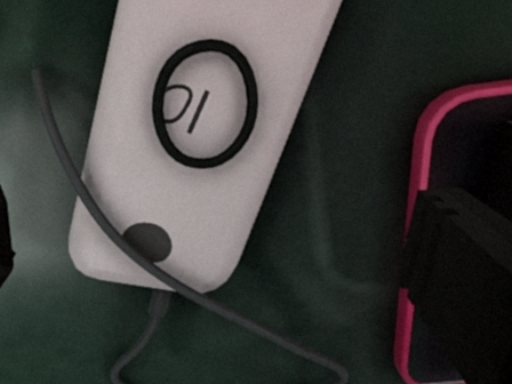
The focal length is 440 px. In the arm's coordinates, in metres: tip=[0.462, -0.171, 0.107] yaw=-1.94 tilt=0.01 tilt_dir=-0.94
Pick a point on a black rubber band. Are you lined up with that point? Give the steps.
Black rubber band: pixel (183, 50)
Spot straight below the gripper: (205, 101)
Gap right in the picture ≈ -0.008 m
Gap up in the picture ≈ 0.017 m
Picture right, in the arm's axes = (cos(yaw), sin(yaw)) = (cos(-1.94), sin(-1.94)) = (-0.361, -0.933)
Picture up, in the arm's axes = (-sin(yaw), cos(yaw)) = (0.933, -0.361)
Move = gap right × picture right + gap up × picture up = -0.008 × (-0.361, -0.933) + 0.017 × (0.933, -0.361) = (0.019, 0.001) m
Goal = tip + move = (0.462, -0.171) + (0.019, 0.001) = (0.481, -0.170) m
Length of the move = √(0.019² + 0.001²) = 0.019 m
Lined up (within 0.02 m)? 0.019 < 0.02, so yes
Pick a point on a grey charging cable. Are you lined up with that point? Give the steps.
Grey charging cable: pixel (172, 282)
Spot straight below the gripper: (205, 101)
Gap right in the picture ≈ -0.011 m
Gap up in the picture ≈ -0.072 m
Picture right, in the arm's axes = (cos(yaw), sin(yaw)) = (cos(-1.94), sin(-1.94)) = (-0.361, -0.933)
Picture up, in the arm's axes = (-sin(yaw), cos(yaw)) = (0.933, -0.361)
Move = gap right × picture right + gap up × picture up = -0.011 × (-0.361, -0.933) + (-0.072) × (0.933, -0.361) = (-0.063, 0.036) m
Goal = tip + move = (0.462, -0.171) + (-0.063, 0.036) = (0.399, -0.135) m
Length of the move = √((-0.063)² + 0.036²) = 0.073 m
Lined up (within 0.02 m)? 0.073 ≥ 0.02, so no
